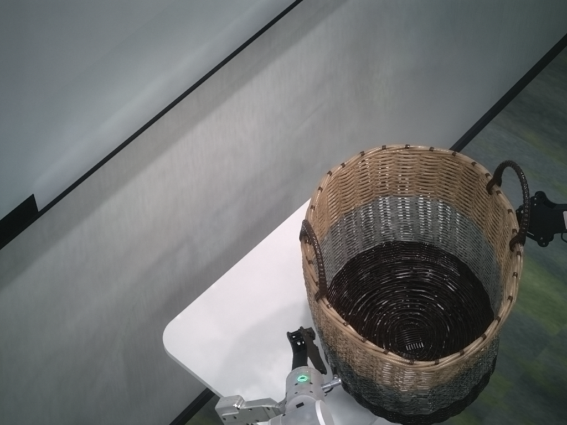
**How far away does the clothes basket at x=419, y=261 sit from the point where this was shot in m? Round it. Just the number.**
2.4

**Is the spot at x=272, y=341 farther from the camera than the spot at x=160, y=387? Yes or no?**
no

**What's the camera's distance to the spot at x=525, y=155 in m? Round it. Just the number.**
3.3

